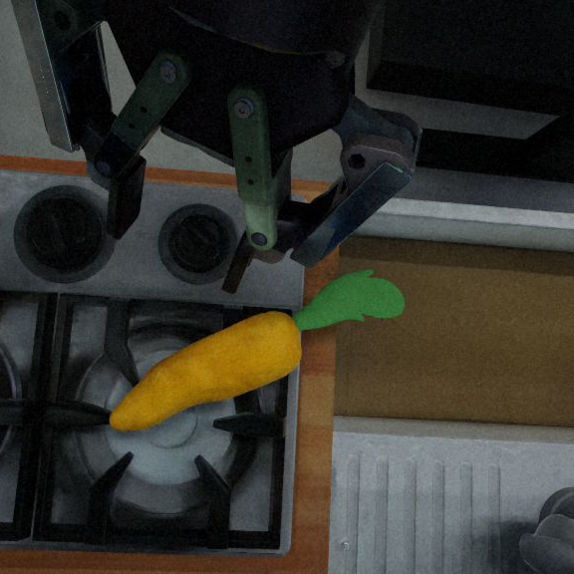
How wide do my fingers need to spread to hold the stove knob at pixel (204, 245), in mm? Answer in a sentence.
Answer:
To grasp the stove knob at pixel (204, 245), the gripper must open about 37 mm.
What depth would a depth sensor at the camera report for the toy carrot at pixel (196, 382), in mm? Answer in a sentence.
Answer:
Seen from the camera, the toy carrot at pixel (196, 382) lies at a depth of 240 mm.
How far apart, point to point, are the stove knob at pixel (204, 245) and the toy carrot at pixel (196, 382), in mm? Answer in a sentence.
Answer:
A straight line from the stove knob at pixel (204, 245) to the toy carrot at pixel (196, 382) would be 79 mm long.
